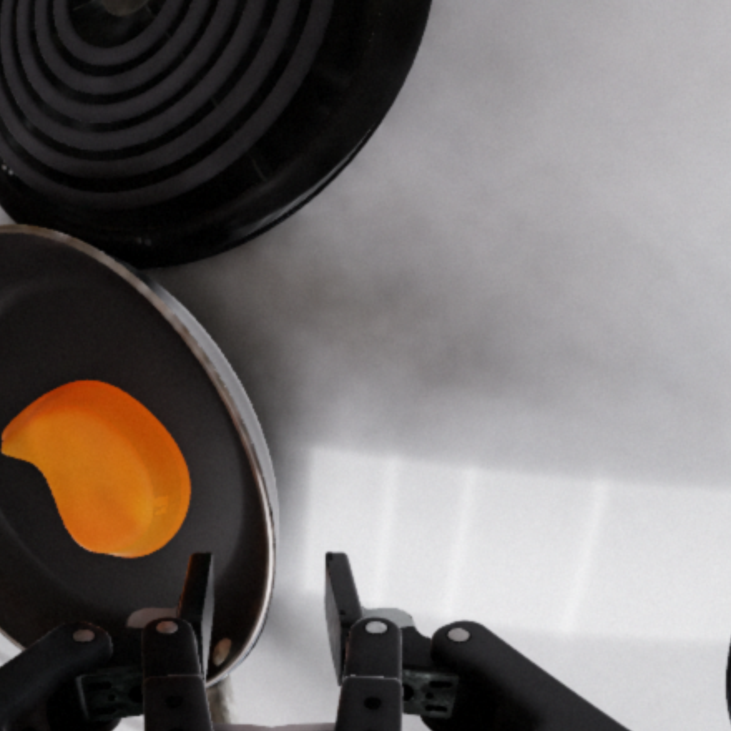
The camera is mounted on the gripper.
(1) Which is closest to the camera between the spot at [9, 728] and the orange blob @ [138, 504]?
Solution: spot at [9, 728]
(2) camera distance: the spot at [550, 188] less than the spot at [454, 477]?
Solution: Yes.
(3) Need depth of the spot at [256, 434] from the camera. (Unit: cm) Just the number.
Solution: 18.6
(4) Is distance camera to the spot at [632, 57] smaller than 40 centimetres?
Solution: Yes.
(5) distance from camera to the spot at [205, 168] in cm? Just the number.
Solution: 20.5
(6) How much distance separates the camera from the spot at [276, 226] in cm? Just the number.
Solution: 21.3
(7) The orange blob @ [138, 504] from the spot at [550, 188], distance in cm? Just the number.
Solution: 18.9
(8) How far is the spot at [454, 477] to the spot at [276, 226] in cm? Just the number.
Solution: 11.1
